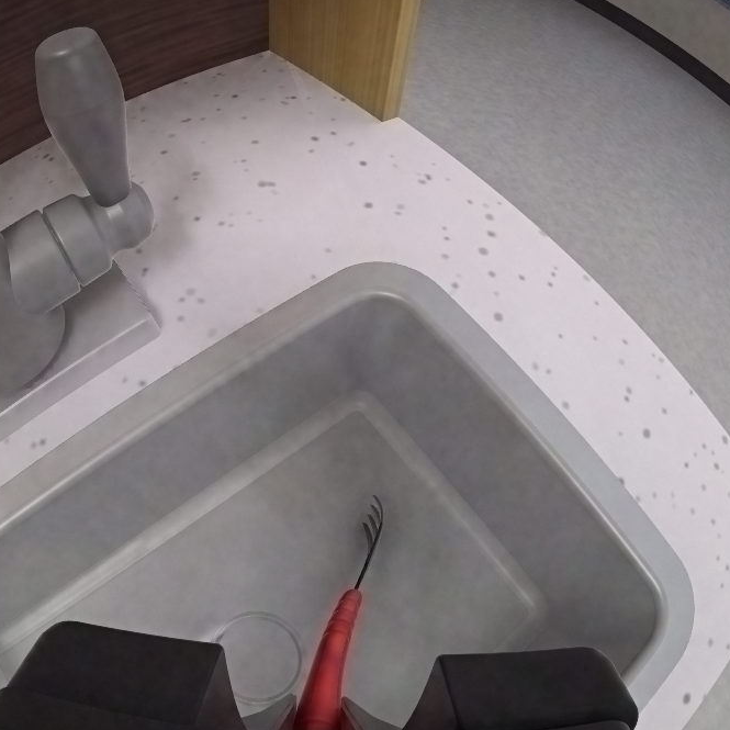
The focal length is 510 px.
<question>The surface at (413, 132) vs the tap lever located at (78, 64): is the first one nearer the camera?
(1) No
(2) Yes</question>
<answer>1</answer>
<question>Pick the farther one: the surface at (47, 198) or the surface at (696, 238).
(1) the surface at (696, 238)
(2) the surface at (47, 198)</question>
<answer>1</answer>
<question>Determine whether the surface at (431, 166) is positioned at a distance of less than 0.14 meters from the camera.
(1) No
(2) Yes</question>
<answer>1</answer>
<question>Please determine how far apart the tap lever located at (78, 64) and the surface at (696, 238) are.
(1) 0.735 meters
(2) 1.560 meters</question>
<answer>2</answer>
<question>How far do you reckon the surface at (431, 166) is from the surface at (413, 132)?
(1) 0.052 meters
(2) 0.028 meters
(3) 0.016 meters</question>
<answer>2</answer>
<question>Give the 3D distance separating the surface at (194, 366) and the surface at (141, 257).
(1) 0.017 meters
(2) 0.010 meters
(3) 0.058 meters
(4) 0.032 meters</question>
<answer>3</answer>
<question>Not the pixel distance, the real one: how far is the surface at (47, 198) from the surface at (706, 264)?
(1) 1.489 meters
(2) 2.932 meters
(3) 5.775 meters</question>
<answer>1</answer>
<question>How far into the scene is the surface at (706, 264), counting from the camera?
(1) 0.552 meters
(2) 1.181 meters</question>
<answer>2</answer>
